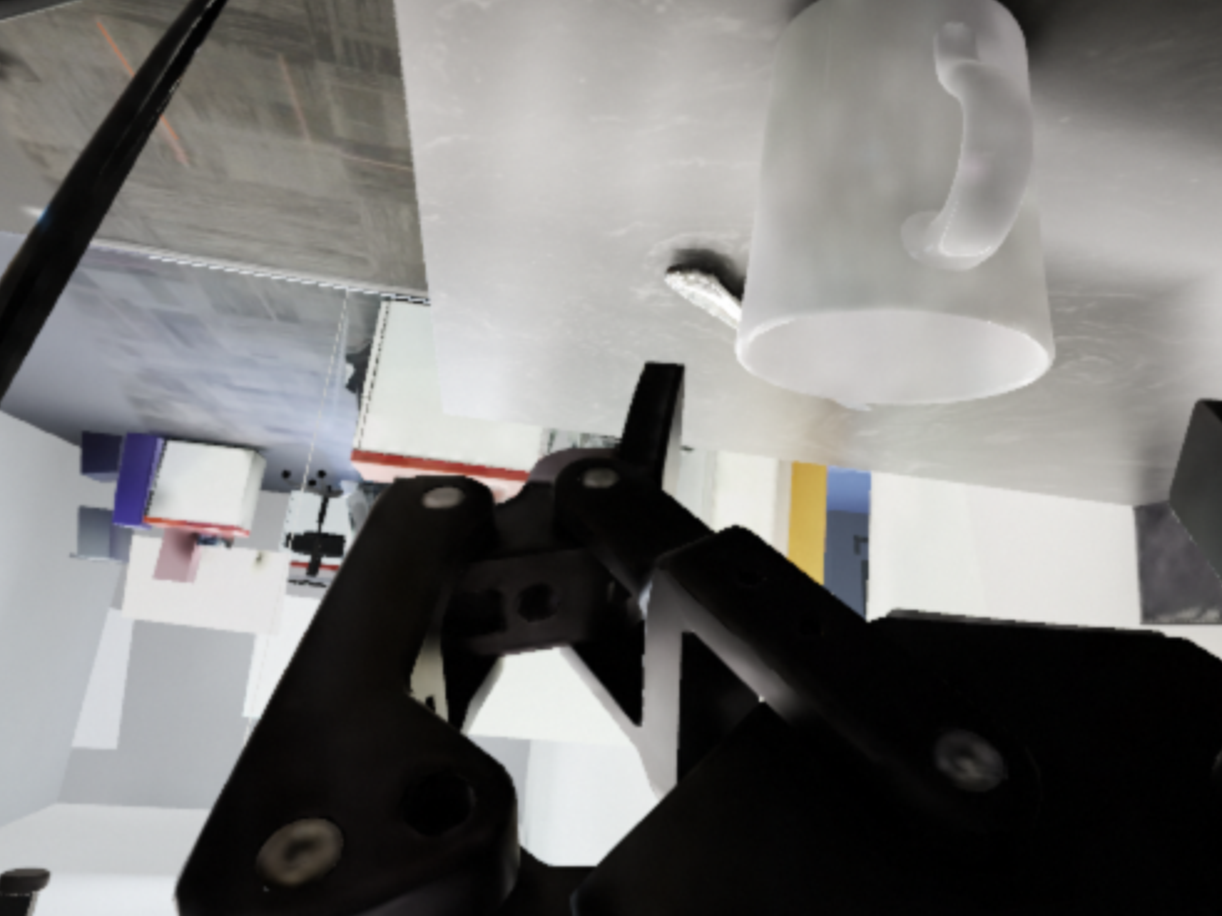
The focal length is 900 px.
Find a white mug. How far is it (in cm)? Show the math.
Location: (884, 80)
Opposite edges: (756, 190), (1037, 190)
Size in pixels = 1037 − 756 = 281 px
Real size ≈ 6.3 cm
Distance from the camera = focal length × real size / size in pixels = 900 × 6.3 / 281 = 20.2 cm
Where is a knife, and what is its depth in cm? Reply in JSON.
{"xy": [690, 277], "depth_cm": 36.9}
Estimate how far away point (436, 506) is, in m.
0.107
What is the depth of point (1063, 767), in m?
0.078
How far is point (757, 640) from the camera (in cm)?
8.2
